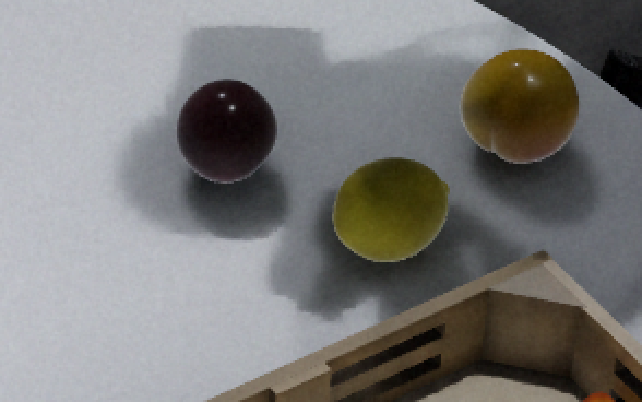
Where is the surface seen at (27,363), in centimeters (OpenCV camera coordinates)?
(-14.3, 7.9, 133.0)

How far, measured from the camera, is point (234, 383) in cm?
132.6

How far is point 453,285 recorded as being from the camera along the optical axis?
1.384 m

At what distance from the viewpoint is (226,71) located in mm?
1502

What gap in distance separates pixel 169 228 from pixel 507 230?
0.571ft

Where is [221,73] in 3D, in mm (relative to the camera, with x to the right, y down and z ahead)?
(-54, -70, 1500)

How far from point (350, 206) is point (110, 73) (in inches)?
7.83

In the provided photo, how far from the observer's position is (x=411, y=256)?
1.398m

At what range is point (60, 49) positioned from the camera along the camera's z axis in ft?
4.953

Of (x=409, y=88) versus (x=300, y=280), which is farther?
(x=409, y=88)

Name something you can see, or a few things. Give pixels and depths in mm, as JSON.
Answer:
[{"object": "purple plum", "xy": [232, 149], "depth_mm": 1401}, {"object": "yellow lemon", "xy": [385, 230], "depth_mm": 1359}, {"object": "orange fruit", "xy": [538, 90], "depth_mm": 1419}]

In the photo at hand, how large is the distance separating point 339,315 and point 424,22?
9.45 inches

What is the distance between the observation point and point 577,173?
1451 mm

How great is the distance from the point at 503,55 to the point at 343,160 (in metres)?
0.100

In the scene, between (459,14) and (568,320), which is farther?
(459,14)

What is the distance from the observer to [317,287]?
137.9 cm

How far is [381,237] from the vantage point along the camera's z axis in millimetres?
1361
